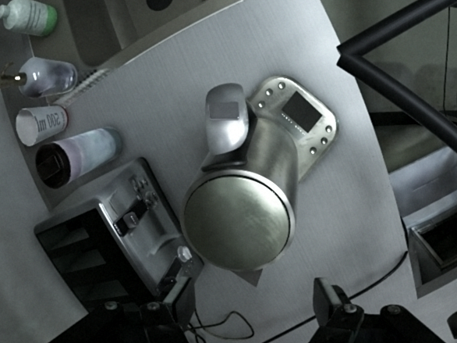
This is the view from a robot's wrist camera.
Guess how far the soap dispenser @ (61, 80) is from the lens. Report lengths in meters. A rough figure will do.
0.44
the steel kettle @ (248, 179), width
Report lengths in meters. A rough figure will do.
0.11
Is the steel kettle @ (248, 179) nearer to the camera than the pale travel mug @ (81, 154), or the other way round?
steel kettle
